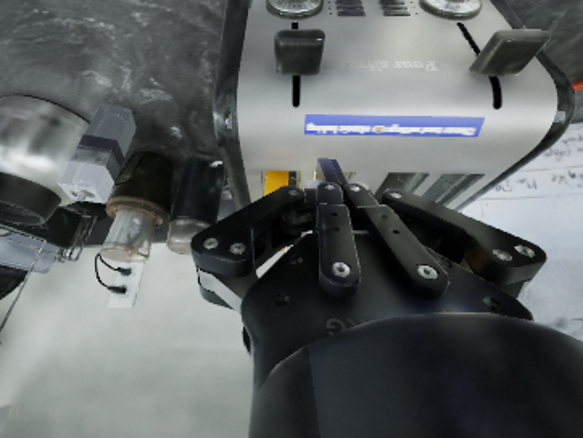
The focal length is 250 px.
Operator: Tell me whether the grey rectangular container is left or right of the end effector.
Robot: left
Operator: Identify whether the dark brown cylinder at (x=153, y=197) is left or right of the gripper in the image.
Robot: left
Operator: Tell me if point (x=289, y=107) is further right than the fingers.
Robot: No
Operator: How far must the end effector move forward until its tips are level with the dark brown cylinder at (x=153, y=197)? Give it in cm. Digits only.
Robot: 22.6
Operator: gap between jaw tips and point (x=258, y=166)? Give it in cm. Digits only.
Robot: 7.1
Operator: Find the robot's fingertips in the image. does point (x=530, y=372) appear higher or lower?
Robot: Lower
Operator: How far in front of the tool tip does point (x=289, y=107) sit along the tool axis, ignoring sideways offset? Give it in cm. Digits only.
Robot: 3.4
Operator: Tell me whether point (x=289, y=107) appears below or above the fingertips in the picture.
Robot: Above
